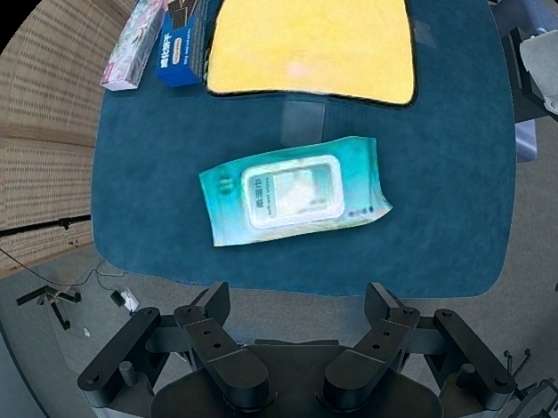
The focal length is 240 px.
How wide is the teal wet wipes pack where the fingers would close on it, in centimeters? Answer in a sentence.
I'd estimate 9.4cm.
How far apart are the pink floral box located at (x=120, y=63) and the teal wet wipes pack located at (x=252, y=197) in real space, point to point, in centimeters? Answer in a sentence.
That's roughly 30.5cm.
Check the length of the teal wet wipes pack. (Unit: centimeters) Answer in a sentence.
It comes to about 20.6cm.
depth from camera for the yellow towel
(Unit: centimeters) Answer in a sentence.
I'd say 24.1cm.
